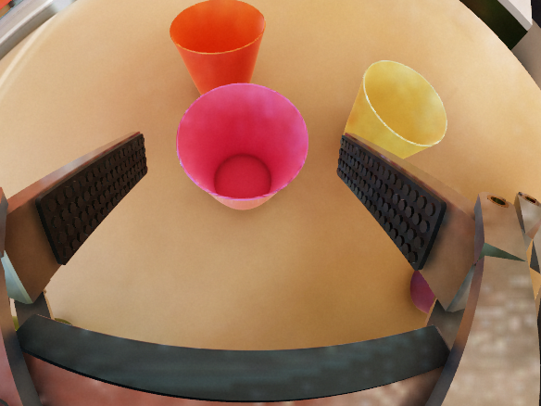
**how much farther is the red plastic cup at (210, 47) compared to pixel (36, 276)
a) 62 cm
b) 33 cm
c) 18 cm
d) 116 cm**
c

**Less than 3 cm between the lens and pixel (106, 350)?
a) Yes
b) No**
a

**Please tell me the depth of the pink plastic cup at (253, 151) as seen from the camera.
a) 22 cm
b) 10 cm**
a

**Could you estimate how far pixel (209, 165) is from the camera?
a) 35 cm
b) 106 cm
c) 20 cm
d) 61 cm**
c

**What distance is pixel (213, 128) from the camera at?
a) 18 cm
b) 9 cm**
a

